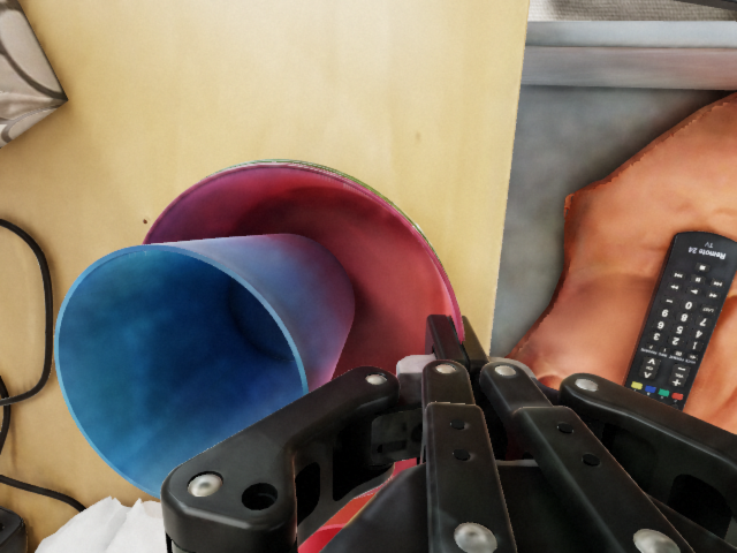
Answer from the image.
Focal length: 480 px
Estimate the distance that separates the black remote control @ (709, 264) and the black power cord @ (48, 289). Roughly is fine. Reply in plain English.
Taking depth into account, the black remote control @ (709, 264) and the black power cord @ (48, 289) are 0.48 meters apart.
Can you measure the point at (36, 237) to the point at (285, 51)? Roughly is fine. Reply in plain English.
The point at (285, 51) lies at a distance from the point at (36, 237) of about 0.19 meters.
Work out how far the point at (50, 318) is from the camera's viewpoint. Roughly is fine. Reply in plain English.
From the lens, the point at (50, 318) is about 0.30 meters away.
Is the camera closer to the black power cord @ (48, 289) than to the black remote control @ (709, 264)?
yes
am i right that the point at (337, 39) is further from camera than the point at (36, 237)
no
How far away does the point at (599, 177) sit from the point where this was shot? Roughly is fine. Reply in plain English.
The point at (599, 177) has a depth from the camera of 0.42 meters.
